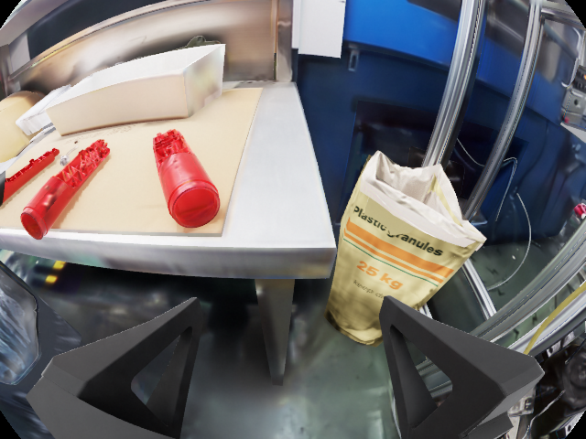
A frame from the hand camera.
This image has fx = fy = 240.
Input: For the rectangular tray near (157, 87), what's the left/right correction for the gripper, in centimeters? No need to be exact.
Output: 19cm left
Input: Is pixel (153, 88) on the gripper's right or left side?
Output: left
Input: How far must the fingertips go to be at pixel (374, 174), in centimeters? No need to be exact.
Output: 44cm
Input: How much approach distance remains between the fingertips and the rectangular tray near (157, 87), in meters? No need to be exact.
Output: 0.24m
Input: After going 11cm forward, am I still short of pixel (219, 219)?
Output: no
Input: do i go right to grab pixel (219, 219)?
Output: no
